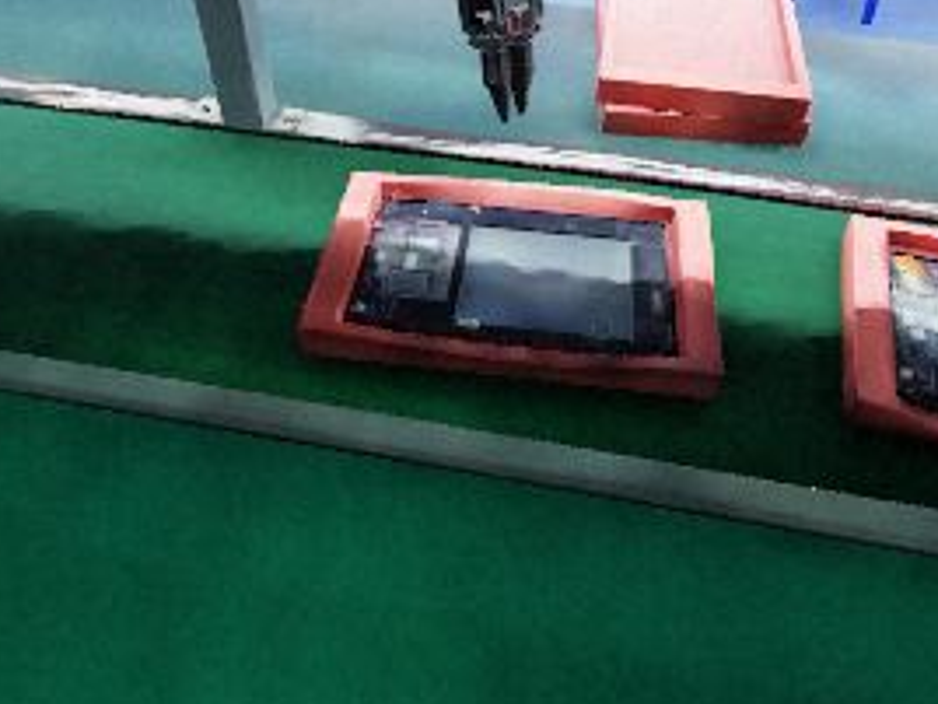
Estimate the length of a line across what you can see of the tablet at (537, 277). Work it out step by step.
Physical size ≈ 26.2 cm
Edge pixels: (364, 257), (671, 294)
Size in pixels = √((671 - 364)² + (294 - 257)²) = 309 px
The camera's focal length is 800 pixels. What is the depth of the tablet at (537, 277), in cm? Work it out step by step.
Distance = focal length · physical size / size in pixels = 800 · 26.2 / 309 = 67.8 cm
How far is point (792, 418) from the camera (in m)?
0.609
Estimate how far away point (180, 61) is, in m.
0.934
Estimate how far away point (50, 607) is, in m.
0.498
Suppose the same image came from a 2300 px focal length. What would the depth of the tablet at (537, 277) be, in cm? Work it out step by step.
Distance = focal length · physical size / size in pixels = 2300 · 26.2 / 309 = 195.0 cm
